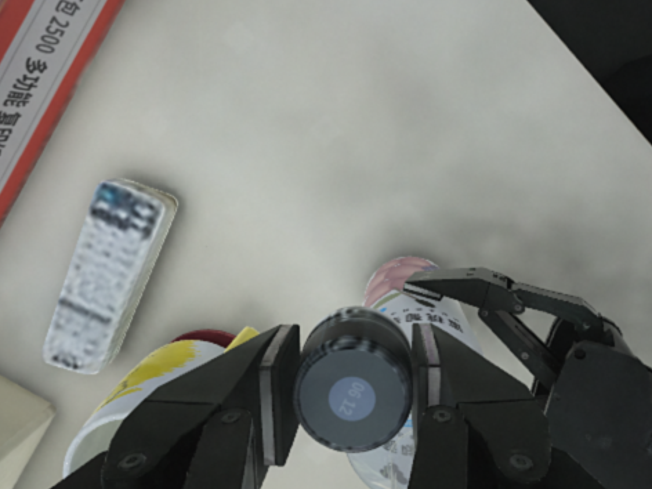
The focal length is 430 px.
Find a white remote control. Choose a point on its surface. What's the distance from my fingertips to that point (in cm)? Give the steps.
Where the fingertips would meet: pixel (356, 369), depth ≈ 12.2 cm
White remote control: pixel (112, 293), depth ≈ 29.6 cm
Forward = object depth − fingertip depth = 29.6 − 12.2 = 17.4 cm
Right of the fingertips ≈ -18.0 cm
Down from the fingertips ≈ 1.7 cm
Straight-line distance = √(forward² + right² + down²) = √(17.4² + (-18.0)² + 1.7²) = 25.1 cm
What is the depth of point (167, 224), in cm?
30.1
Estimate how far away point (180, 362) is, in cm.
28.0
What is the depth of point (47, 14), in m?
0.253
